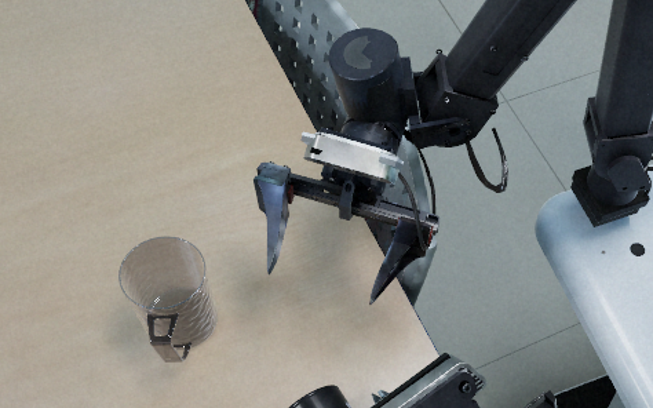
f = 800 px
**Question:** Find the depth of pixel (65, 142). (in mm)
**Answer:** 982

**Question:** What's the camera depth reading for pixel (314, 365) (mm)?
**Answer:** 819

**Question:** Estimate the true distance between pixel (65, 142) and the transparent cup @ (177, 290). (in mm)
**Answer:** 239

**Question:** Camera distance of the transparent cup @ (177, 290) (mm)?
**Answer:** 865

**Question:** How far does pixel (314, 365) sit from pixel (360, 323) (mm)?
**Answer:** 67

